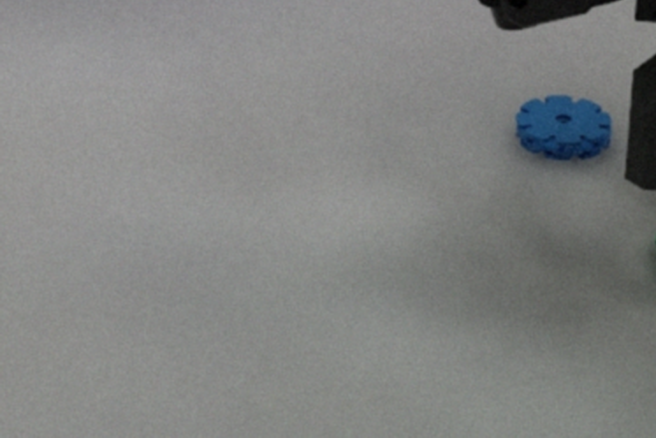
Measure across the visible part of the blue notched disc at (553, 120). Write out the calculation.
Actual span: about 3.4 cm
Edge pixels: (515, 120), (611, 120)
Span in the image = 611 - 515 = 96 px
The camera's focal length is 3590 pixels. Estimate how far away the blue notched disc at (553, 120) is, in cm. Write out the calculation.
Distance = focal length * actual span / span in the image = 3590 * 3.4 / 96 = 127.1 cm
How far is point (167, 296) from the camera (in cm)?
115.0
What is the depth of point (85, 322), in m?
1.134
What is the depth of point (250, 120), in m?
1.251
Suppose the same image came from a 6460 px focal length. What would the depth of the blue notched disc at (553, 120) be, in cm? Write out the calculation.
Distance = focal length * actual span / span in the image = 6460 * 3.4 / 96 = 228.8 cm
